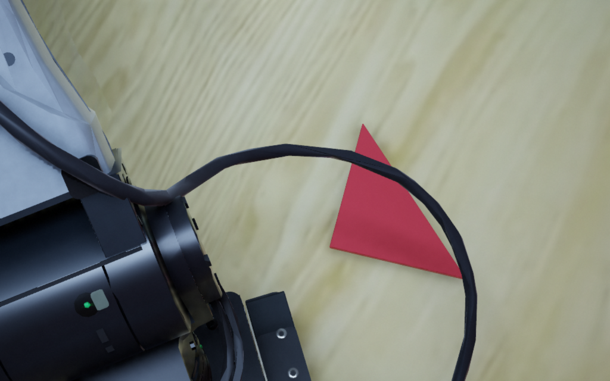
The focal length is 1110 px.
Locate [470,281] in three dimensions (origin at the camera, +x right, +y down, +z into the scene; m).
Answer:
(0.073, 0.040, 0.492)

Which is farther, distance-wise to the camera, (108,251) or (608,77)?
(608,77)

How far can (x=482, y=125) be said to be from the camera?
2.221 feet

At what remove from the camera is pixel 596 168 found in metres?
0.66

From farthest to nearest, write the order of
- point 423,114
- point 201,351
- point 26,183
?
1. point 423,114
2. point 201,351
3. point 26,183

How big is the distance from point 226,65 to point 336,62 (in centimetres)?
7.0

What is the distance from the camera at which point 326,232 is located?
0.66m

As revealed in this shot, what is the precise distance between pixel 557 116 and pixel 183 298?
37.0 cm

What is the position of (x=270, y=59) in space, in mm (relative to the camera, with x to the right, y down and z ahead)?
(-22, -83, 701)

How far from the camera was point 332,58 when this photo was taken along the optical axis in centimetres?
69.9

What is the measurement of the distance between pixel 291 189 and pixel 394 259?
0.251ft

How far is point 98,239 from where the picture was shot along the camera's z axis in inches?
13.56

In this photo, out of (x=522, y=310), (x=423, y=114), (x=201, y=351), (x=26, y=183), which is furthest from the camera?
(x=423, y=114)

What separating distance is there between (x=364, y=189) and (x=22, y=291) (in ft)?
1.13

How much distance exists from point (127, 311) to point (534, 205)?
1.193 ft

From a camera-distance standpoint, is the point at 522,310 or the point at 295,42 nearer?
the point at 522,310

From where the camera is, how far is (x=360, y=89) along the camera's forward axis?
2.265ft

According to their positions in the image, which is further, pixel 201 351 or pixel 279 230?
pixel 279 230

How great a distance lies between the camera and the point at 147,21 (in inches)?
28.19

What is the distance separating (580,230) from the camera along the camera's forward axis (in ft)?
2.13

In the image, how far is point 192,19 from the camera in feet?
2.34

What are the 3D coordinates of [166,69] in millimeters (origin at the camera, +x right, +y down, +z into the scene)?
(-88, -76, 703)

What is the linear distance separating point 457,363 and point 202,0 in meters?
0.33
